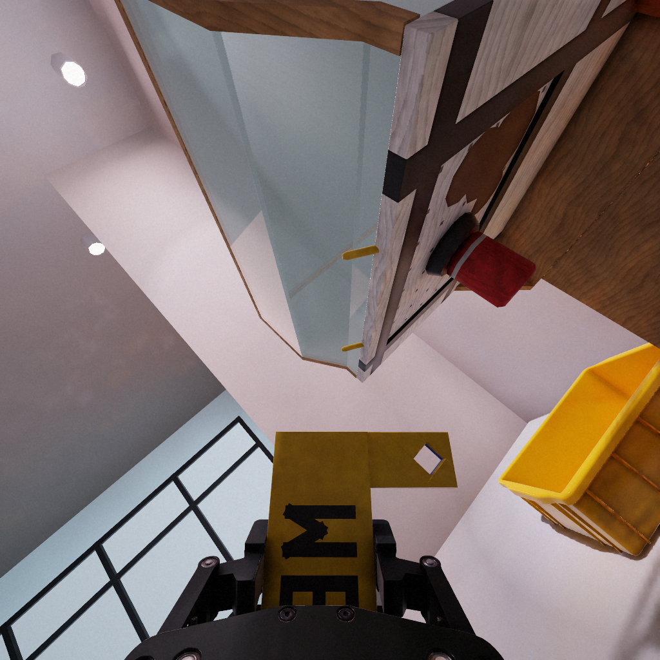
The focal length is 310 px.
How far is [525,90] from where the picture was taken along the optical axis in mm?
135

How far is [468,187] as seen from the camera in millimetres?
170

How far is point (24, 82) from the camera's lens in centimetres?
114.2

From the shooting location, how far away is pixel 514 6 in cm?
9.0

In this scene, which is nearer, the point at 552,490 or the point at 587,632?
the point at 587,632

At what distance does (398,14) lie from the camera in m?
0.08

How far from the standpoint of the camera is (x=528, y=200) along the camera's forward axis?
11.31 inches

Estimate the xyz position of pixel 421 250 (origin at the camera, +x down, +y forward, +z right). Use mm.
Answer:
(-47, 182, 54)

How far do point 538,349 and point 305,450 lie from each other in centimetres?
64.5

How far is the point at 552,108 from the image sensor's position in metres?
0.18

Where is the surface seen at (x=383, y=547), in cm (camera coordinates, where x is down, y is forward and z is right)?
(8.6, 12.3, 2.1)

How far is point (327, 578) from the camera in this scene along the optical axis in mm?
121

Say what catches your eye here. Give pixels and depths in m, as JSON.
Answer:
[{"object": "red cylinder", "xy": [504, 274], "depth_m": 0.183}, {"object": "sign", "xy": [309, 565], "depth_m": 0.123}]

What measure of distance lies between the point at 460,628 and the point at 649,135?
0.30 metres

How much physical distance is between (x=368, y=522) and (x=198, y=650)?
0.240 feet

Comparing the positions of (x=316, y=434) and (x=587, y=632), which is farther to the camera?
(x=587, y=632)

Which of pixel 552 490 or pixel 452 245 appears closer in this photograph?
pixel 452 245

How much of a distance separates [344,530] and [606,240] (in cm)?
30.8
